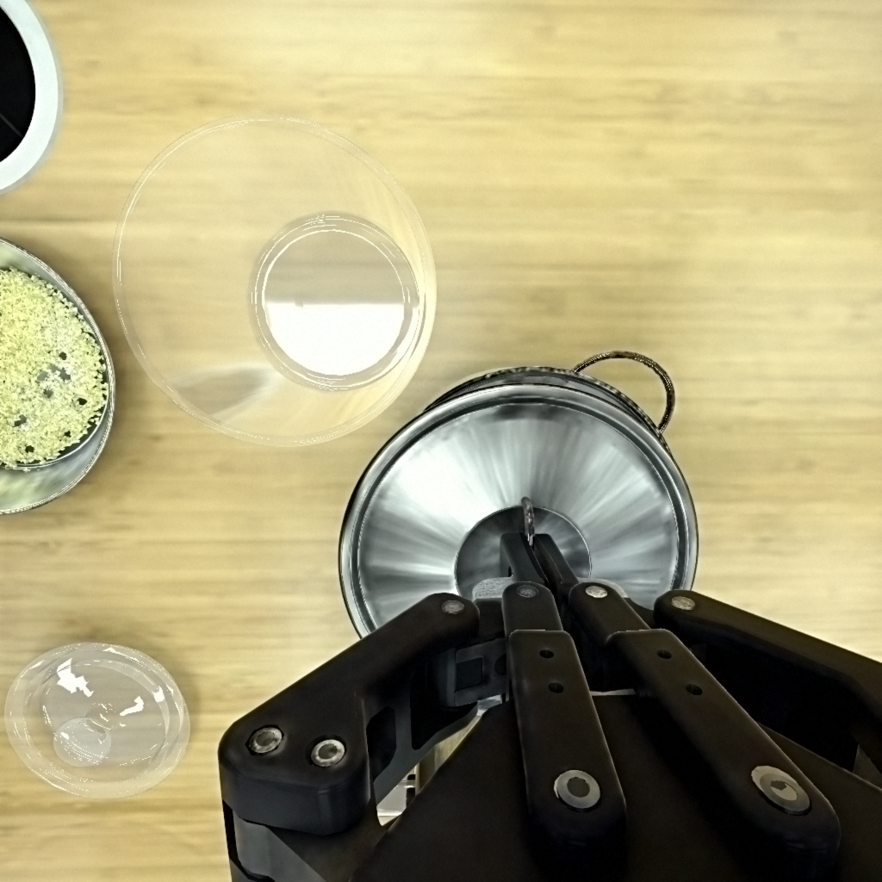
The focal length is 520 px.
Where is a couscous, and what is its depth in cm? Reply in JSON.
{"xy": [71, 416], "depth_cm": 24.1}
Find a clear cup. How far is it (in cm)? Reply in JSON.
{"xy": [277, 276], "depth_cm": 22.7}
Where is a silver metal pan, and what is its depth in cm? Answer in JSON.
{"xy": [44, 489], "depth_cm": 23.4}
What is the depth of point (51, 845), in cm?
29.6
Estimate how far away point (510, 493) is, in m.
0.17
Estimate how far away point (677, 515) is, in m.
0.17
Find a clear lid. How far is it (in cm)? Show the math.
Location: (127, 699)
Endpoints: (4, 720), (189, 720)
Size in the image = 189 - 4 = 185 px
Actual size ≈ 9.1 cm
Depth = focal length · actual size / size in the image = 520 · 9.1 / 185 = 25.6 cm
